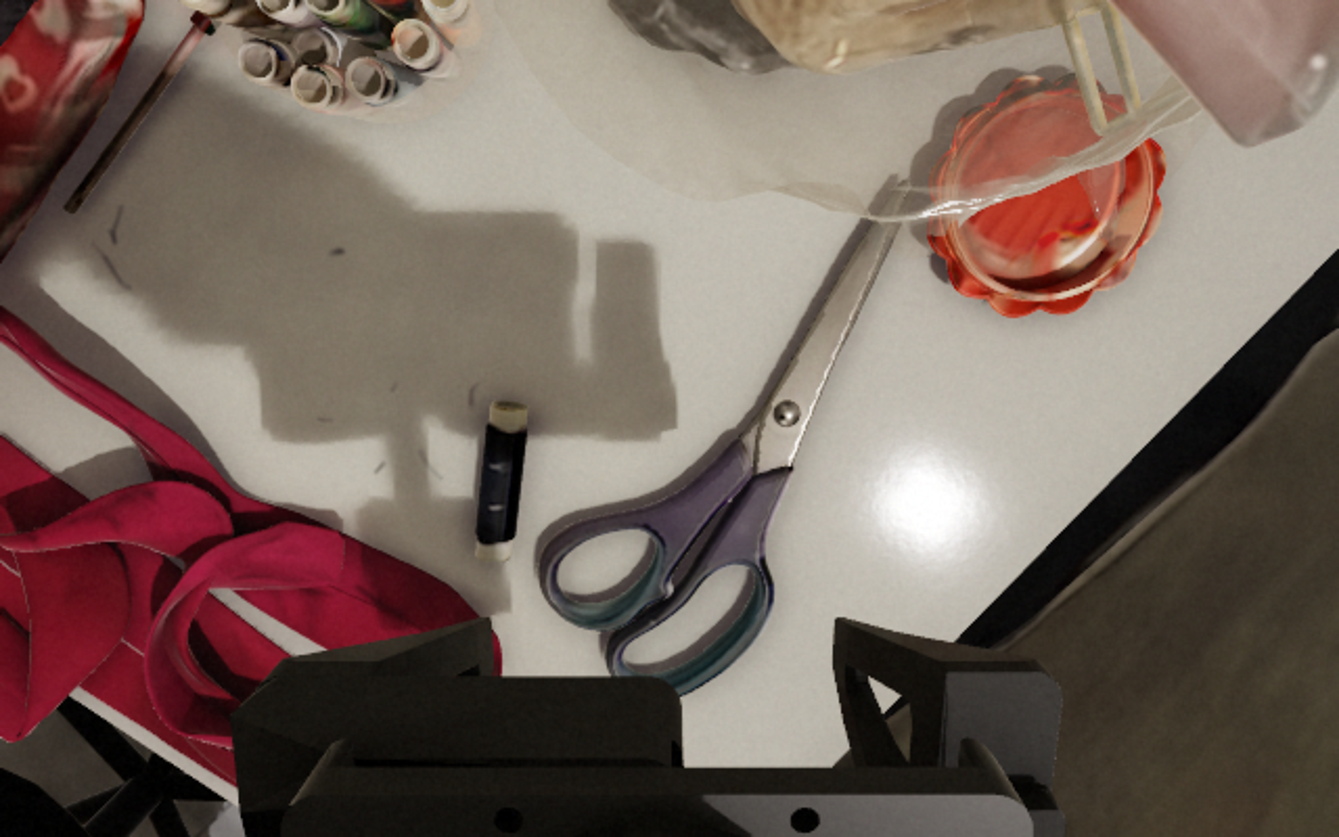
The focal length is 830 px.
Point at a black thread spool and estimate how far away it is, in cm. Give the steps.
Pixel: (505, 465)
Opposite edges: (493, 562), (509, 402)
Size in the image = sqrt((509 - 493)^2 + (562 - 402)^2) = 161 px
Physical size ≈ 6.1 cm
Depth = focal length * physical size / size in the image = 830 * 6.1 / 161 = 31.4 cm
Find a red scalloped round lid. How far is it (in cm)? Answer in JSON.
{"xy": [1036, 260], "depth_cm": 30.3}
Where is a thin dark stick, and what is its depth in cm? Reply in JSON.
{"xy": [120, 137], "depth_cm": 29.1}
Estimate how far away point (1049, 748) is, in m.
0.14
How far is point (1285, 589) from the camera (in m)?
0.64
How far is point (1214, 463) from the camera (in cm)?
81.9
